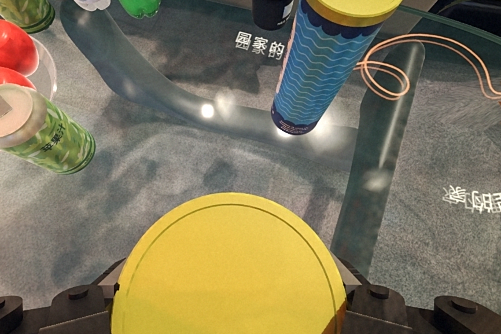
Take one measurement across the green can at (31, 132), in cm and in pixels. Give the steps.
True span ≈ 6.7 cm
Endpoints: (21, 158), (46, 98)
Span in pixels = √((46 − 21)² + (158 − 98)²) = 65 px
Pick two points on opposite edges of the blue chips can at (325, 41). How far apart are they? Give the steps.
True span ≈ 6.6 cm
Endpoints: (294, 20), (357, 63)
Span in pixels = √((357 − 294)² + (63 − 20)²) = 76 px
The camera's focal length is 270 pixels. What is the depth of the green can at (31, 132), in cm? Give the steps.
Depth = focal length × true span / span in pixels = 270 × 6.7 / 65 = 27.8 cm
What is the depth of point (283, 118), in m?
0.336
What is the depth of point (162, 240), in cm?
8.6
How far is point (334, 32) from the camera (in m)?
0.194
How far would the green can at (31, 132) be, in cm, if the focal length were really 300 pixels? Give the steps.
Depth = focal length × true span / span in pixels = 300 × 6.7 / 65 = 30.9 cm
